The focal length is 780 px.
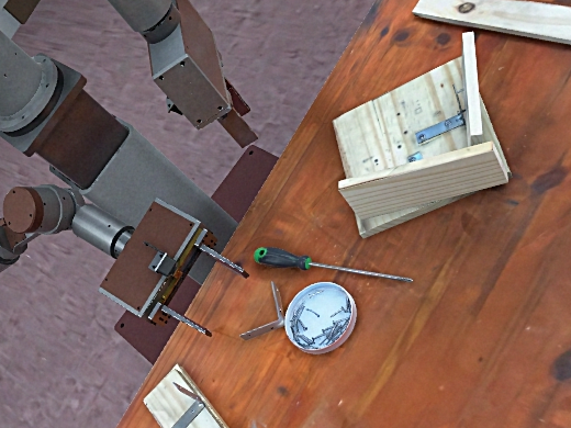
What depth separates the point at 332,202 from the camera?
1104 mm

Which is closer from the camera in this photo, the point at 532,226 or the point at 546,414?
the point at 546,414

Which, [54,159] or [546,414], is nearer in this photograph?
[546,414]

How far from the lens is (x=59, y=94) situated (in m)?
1.193

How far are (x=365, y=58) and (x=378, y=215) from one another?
29.2 cm

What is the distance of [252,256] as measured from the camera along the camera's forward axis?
1.125 m

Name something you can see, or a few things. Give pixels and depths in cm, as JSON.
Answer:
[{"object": "white screw bowl", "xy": [333, 294], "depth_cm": 102.4}]

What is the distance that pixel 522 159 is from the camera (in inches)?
39.26

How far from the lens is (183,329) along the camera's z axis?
43.99 inches

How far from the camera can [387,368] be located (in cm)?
93.8

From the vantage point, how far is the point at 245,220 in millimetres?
1166

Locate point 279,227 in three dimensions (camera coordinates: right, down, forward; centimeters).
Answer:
(-0.9, 2.1, 112.7)

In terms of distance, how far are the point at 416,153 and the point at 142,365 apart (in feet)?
4.611

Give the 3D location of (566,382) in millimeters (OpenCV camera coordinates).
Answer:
(292, 178, 836)

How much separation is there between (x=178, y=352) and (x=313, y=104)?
0.426 meters

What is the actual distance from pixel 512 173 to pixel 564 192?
0.070m

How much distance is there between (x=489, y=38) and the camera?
3.663 feet
